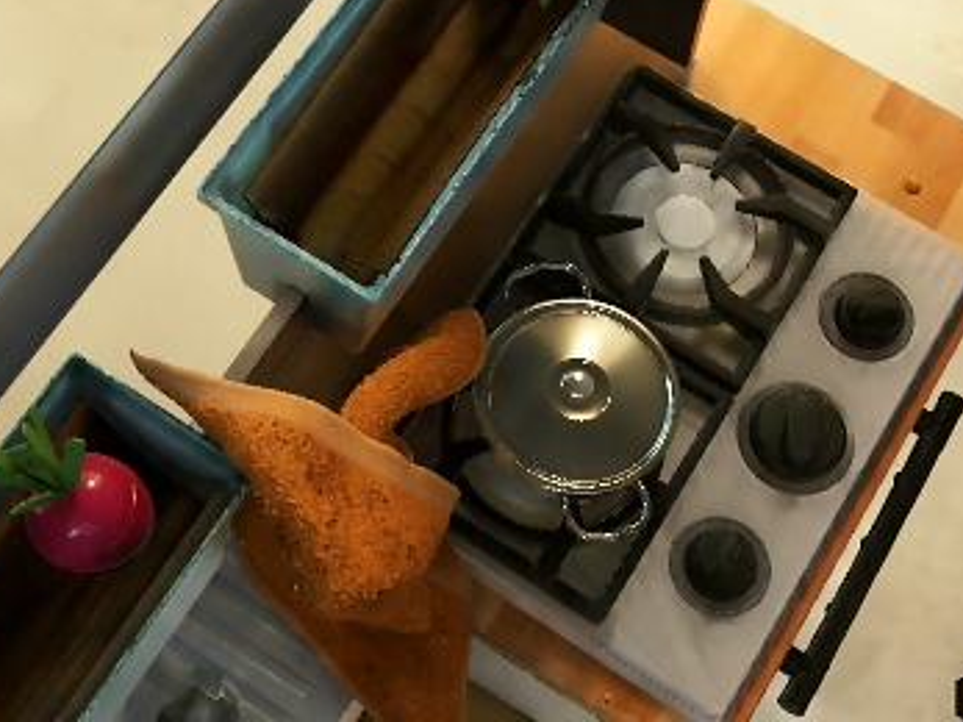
Determine whether the pot lid is narrower than 0.04m.
A. No
B. Yes
A. No
Determine whether the stove knob @ (786,426) is narrower than 0.09m.
A. No
B. Yes
B. Yes
Which one's further back, the pot lid or the orange towel @ (320,484)?
A. the orange towel
B. the pot lid
B. the pot lid
How far away does the stove knob @ (786,426) sit from the point where this was shot?
A. 1.756m
B. 3.077m
C. 1.003m
D. 5.389m
C. 1.003m
Work out how far the black bar is from the camera's viewpoint.
A. 0.631m
B. 0.373m
C. 1.804m
D. 1.067m
D. 1.067m
Using depth, how far is the stove knob @ (786,426) from the black bar @ (861,573)?
A. 0.065m
B. 0.225m
C. 0.121m
D. 0.419m
C. 0.121m
